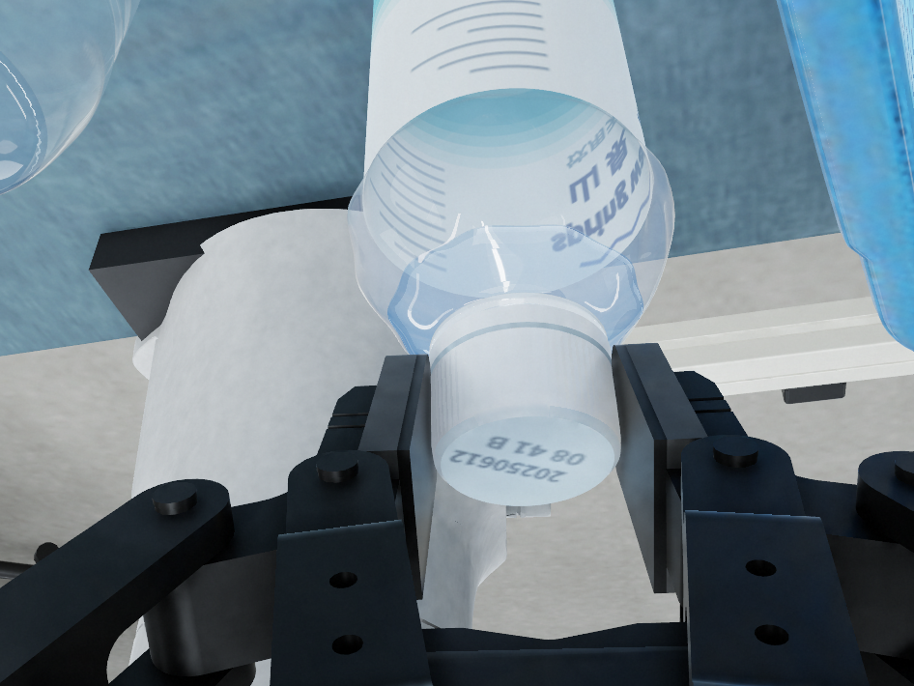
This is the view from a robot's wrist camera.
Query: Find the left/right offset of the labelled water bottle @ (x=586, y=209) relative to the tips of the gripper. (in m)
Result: 0.009 right
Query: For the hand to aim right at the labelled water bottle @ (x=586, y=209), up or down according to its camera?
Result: up
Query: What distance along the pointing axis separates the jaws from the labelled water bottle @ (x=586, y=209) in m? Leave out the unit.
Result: 0.014
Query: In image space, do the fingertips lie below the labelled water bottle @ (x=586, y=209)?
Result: yes
